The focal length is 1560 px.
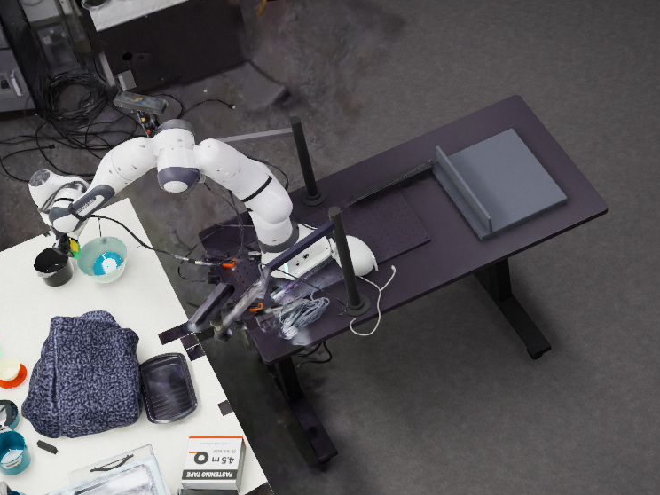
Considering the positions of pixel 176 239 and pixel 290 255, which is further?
pixel 176 239

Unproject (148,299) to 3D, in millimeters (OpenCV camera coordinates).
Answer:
(-575, 164, 4930)

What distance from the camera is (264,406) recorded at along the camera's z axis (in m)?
5.540

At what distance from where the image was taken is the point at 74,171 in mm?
6458

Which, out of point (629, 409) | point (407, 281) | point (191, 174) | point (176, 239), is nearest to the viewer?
point (191, 174)

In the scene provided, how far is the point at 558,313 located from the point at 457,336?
1.224ft

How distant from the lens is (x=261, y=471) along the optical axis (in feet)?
14.597

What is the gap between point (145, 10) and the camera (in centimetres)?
638.0

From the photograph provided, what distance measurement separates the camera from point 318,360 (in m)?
5.633

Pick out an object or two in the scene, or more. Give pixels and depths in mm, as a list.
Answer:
- black ribbed tray (158, 391): 4686 mm
- grey flat square panel (490, 175): 5070 mm
- black saucepan (61, 270): 4966 mm
- light green bowl (96, 247): 5029 mm
- dark blue cloth (77, 353): 4622 mm
- teal pot (4, 457): 4621 mm

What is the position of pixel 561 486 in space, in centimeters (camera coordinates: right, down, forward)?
(76.7, 79.0, 514.4)

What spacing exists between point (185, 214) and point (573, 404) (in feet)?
5.856

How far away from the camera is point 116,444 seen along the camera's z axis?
15.053 feet

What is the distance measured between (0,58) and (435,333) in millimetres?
2197

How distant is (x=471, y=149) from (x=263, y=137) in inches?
28.23

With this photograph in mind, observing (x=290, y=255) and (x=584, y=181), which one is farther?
(x=584, y=181)

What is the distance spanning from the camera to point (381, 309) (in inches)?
189.74

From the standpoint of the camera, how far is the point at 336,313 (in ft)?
15.866
